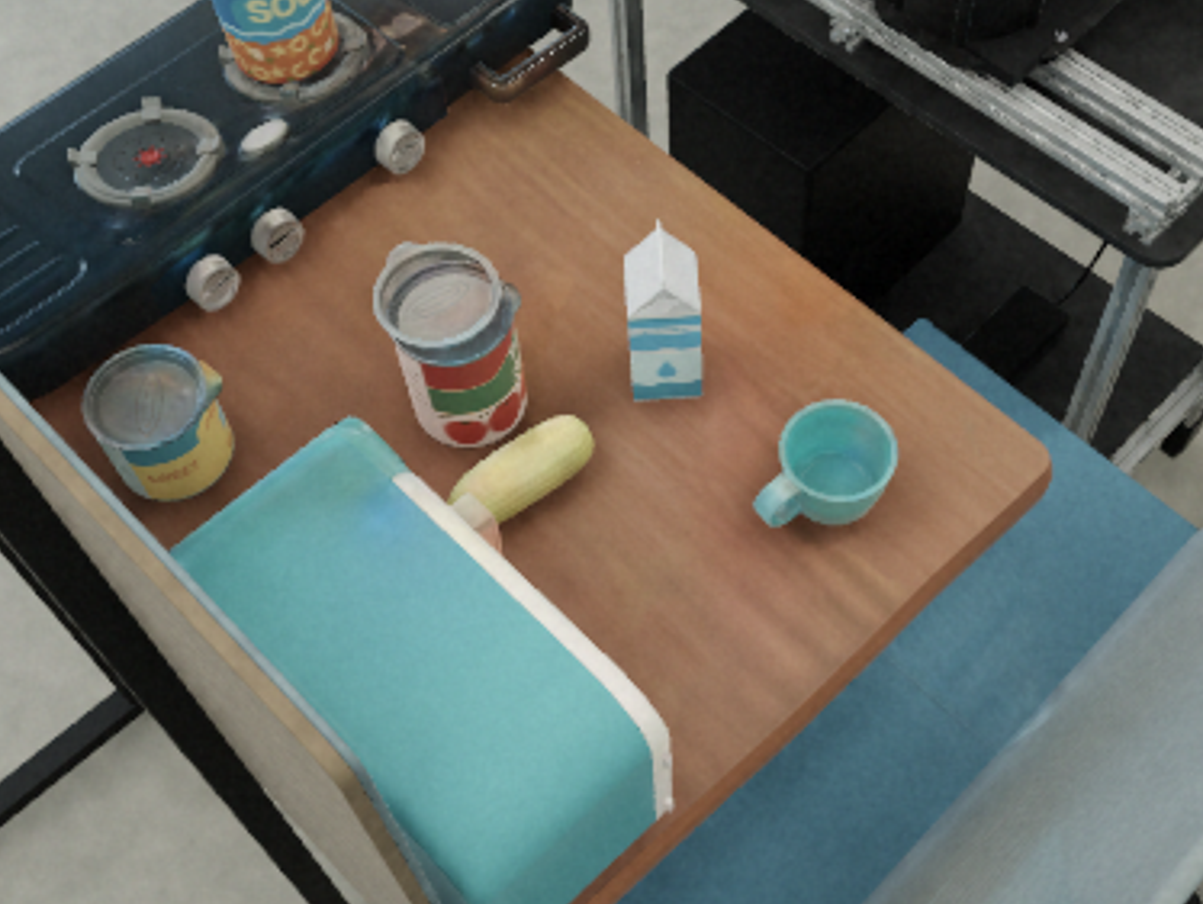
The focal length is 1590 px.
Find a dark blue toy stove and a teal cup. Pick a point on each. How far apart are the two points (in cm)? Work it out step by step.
Dark blue toy stove: pixel (33, 220), depth ~ 88.8 cm
Teal cup: pixel (850, 474), depth ~ 84.0 cm
Difference in the image plane ~ 47.3 cm
Depth difference = 88.8 - 84.0 = 4.8 cm
Distance = sqrt(difference in the image plane**2 + depth difference**2) = sqrt(47.3**2 + 4.8**2) = 47.5 cm
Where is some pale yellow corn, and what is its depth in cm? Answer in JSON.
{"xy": [548, 464], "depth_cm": 81.8}
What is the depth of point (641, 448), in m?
0.854
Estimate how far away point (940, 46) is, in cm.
96.2
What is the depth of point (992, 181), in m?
1.783
